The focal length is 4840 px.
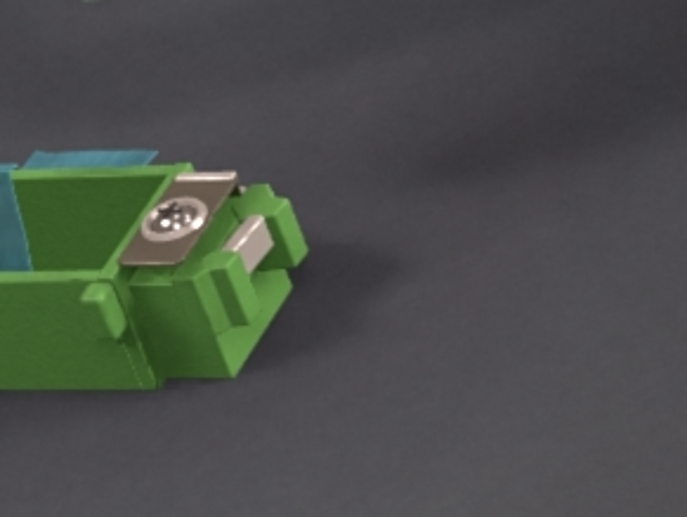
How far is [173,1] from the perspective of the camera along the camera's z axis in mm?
545

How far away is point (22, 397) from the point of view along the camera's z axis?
0.487m

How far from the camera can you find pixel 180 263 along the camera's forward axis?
470 mm

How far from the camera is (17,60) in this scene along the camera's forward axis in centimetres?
54.6

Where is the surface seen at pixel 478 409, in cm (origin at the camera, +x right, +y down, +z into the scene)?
(1.3, 1.4, 46.0)

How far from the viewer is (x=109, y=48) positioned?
0.541 m

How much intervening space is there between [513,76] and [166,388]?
0.182 ft

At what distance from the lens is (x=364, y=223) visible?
1.620ft

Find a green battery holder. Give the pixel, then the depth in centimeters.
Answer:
[97, 291], 47.2 centimeters

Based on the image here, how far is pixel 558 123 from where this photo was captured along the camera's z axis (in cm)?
49.8

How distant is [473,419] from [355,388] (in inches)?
0.61

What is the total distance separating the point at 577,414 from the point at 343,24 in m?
0.088

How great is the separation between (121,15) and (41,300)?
7.5 centimetres

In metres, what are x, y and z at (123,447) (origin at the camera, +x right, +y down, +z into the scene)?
(-0.022, 0.019, 0.474)

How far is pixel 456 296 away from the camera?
1.565 feet
